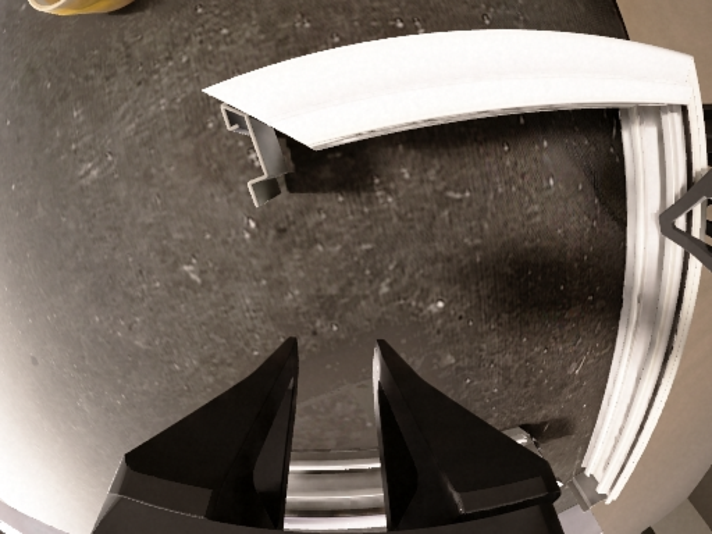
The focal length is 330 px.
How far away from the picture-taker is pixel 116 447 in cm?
26.6

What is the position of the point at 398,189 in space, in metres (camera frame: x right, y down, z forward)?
(0.026, -0.047, 0.196)

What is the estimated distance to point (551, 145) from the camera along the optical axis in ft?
0.621

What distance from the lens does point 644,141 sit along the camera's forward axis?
0.173 meters

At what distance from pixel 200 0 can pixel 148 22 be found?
41mm

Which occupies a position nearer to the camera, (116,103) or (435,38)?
(435,38)

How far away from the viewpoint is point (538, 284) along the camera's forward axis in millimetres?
222

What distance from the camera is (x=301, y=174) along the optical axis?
0.190m

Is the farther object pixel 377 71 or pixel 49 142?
pixel 49 142

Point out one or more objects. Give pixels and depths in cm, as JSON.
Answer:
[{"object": "grey metal corner connector", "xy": [586, 486], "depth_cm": 29.6}, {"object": "white frame profile", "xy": [459, 86], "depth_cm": 11.0}]

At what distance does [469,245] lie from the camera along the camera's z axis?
210 mm

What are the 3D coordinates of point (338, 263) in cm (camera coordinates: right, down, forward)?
(-1.1, -0.2, 20.9)

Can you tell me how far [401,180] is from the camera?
0.637 feet

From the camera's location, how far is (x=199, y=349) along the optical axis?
22.6 centimetres

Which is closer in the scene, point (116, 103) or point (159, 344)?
point (116, 103)

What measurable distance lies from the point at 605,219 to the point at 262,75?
25.8 centimetres

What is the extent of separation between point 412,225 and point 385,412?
131mm

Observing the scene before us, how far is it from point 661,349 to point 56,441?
0.700 meters
